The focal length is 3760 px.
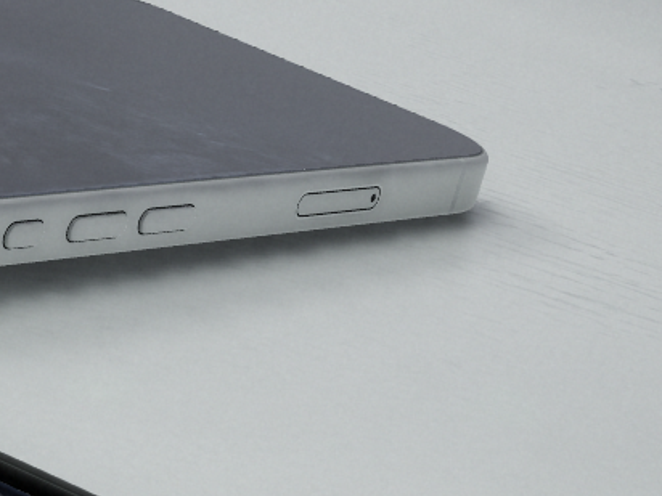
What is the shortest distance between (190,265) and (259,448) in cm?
6.4

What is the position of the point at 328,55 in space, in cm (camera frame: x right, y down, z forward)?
(0.0, -3.0, 57.5)

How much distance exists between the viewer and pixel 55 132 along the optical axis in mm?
437

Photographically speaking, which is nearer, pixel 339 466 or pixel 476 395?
pixel 339 466

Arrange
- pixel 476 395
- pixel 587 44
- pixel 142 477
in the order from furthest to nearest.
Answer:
pixel 587 44 > pixel 476 395 > pixel 142 477

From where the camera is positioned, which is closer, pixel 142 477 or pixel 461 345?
pixel 142 477

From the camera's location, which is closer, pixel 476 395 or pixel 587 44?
pixel 476 395

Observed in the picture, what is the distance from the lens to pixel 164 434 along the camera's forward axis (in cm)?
37.2

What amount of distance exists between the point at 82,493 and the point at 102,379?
0.08 m

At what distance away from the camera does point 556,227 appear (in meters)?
0.50

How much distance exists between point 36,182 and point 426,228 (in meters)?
0.08

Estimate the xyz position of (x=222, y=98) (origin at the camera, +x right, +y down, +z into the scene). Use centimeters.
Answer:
(-1.4, -1.9, 48.1)

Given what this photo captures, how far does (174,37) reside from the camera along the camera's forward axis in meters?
0.51

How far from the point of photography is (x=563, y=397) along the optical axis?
16.62 inches

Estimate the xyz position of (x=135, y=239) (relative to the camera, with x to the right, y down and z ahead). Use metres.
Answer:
(-0.022, -0.001, 0.425)

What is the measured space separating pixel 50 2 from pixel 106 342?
12.1cm

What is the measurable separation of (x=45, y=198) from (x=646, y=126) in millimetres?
196

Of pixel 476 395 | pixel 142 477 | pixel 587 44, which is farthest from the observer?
pixel 587 44

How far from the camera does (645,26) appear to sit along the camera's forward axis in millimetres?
674

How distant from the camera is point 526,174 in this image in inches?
20.85

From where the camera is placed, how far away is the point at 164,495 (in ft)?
1.16

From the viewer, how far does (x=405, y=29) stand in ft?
2.01

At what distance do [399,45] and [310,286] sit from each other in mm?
162
